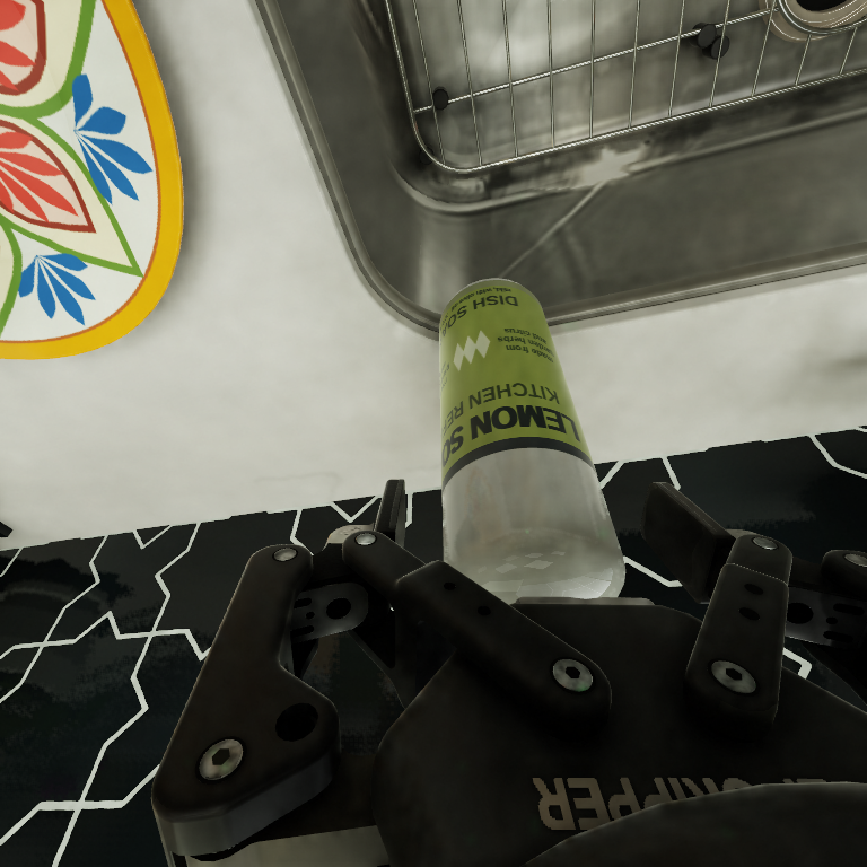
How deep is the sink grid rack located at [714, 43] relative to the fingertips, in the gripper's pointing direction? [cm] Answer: 27.4 cm
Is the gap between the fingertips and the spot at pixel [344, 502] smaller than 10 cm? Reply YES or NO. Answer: NO
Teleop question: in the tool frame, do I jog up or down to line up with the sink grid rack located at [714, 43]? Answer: up
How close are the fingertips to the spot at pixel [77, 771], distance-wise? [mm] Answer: 366 mm
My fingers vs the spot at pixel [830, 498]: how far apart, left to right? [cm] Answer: 24.0 cm right
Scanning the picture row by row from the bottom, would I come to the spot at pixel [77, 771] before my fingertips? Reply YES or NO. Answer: YES
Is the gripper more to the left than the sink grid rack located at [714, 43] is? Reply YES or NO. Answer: YES
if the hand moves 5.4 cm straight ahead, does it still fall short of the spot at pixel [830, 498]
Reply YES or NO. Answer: YES
